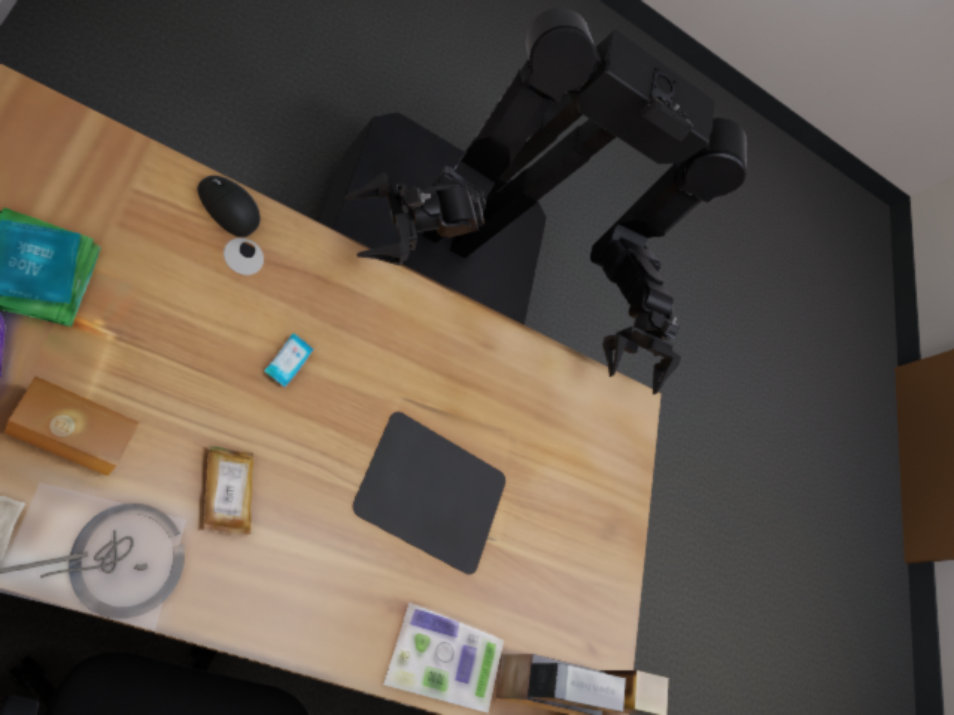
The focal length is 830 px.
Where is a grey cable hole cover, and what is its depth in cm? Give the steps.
Position in the image: (236, 265)
Opposite edges: (223, 256), (263, 256)
Size in the image = 263 − 223 = 40 px
Physical size ≈ 6.8 cm
Distance = focal length × physical size / size in the image = 830 × 6.8 / 40 = 141.1 cm
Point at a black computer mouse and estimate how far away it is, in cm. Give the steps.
Position in the image: (245, 216)
Opposite edges: (203, 178), (255, 230)
Size in the image = √((255 − 203)² + (230 − 178)²) = 74 px
Physical size ≈ 12.0 cm
Distance = focal length × physical size / size in the image = 830 × 12.0 / 74 = 134.6 cm
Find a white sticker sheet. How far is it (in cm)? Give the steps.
Position in the image: (421, 650)
Opposite edges: (436, 698), (456, 621)
Size in the image = √((456 − 436)² + (698 − 621)²) = 80 px
Physical size ≈ 12.7 cm
Distance = focal length × physical size / size in the image = 830 × 12.7 / 80 = 131.8 cm
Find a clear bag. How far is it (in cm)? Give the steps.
Position in the image: (137, 575)
Opposite edges: (17, 534), (180, 574)
Size in the image = √((180 − 17)² + (574 − 534)²) = 168 px
Physical size ≈ 22.3 cm
Distance = focal length × physical size / size in the image = 830 × 22.3 / 168 = 110.2 cm
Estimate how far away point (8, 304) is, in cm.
119.1
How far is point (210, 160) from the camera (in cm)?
229.3
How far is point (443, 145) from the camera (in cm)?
241.5
